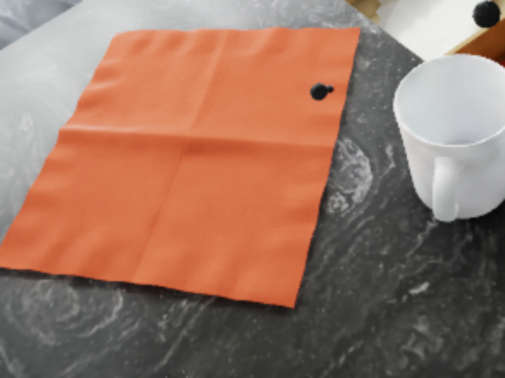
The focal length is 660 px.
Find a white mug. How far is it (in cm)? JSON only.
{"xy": [448, 170], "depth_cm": 36.4}
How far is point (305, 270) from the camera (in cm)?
43.3
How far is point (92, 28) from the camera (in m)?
0.654
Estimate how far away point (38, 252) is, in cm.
48.9
